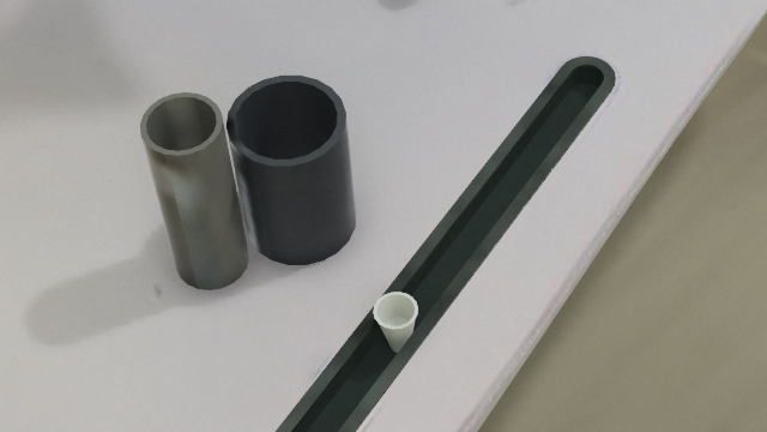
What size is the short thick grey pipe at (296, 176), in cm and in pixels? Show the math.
True size ~ 6.9 cm
Endpoints: (277, 76), (313, 262)
Size in pixels = sqrt((313 - 277)**2 + (262 - 76)**2) = 189 px
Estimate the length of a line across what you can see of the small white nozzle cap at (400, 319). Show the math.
True size ~ 1.6 cm
Endpoints: (386, 294), (409, 335)
Size in pixels = sqrt((409 - 386)**2 + (335 - 294)**2) = 47 px
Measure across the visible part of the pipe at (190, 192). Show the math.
True size ~ 2.7 cm
Endpoints: (157, 199), (235, 183)
Size in pixels = sqrt((235 - 157)**2 + (199 - 183)**2) = 80 px
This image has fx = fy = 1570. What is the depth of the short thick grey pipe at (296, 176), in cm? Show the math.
Depth = focal length * true size / size in pixels = 1570 * 6.9 / 189 = 57.3 cm
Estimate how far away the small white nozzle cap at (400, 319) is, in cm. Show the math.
Depth = focal length * true size / size in pixels = 1570 * 1.6 / 47 = 53.4 cm
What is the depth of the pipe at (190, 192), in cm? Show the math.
Depth = focal length * true size / size in pixels = 1570 * 2.7 / 80 = 53.0 cm
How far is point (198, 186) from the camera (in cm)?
51.5
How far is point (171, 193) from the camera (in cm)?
51.9
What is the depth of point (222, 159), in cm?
51.5
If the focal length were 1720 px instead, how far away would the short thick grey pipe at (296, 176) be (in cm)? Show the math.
Depth = focal length * true size / size in pixels = 1720 * 6.9 / 189 = 62.8 cm
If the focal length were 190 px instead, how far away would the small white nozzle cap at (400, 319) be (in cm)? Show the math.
Depth = focal length * true size / size in pixels = 190 * 1.6 / 47 = 6.5 cm
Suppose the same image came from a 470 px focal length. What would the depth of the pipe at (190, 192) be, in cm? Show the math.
Depth = focal length * true size / size in pixels = 470 * 2.7 / 80 = 15.9 cm
